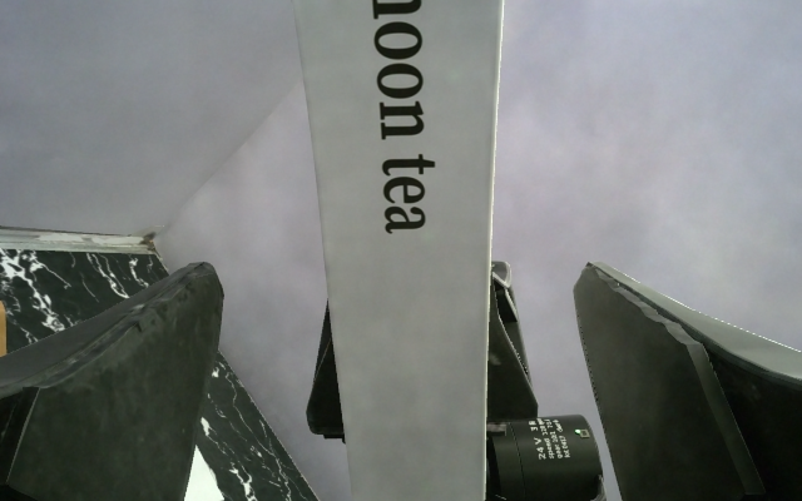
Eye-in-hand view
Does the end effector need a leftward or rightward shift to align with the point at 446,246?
I'd say right.

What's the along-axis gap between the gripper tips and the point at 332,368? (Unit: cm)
2.4 centimetres from the fingertips.

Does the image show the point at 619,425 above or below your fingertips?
The point at 619,425 appears below the fingertips in the image.

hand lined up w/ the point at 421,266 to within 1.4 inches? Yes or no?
yes

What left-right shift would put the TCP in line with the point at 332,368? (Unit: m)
About 0.025 metres left, I think.

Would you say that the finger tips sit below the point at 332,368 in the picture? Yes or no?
No.

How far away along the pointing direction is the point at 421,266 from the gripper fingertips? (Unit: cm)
0.6 centimetres along the approach axis.

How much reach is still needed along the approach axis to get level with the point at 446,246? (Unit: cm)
That'd be 0.8 centimetres.

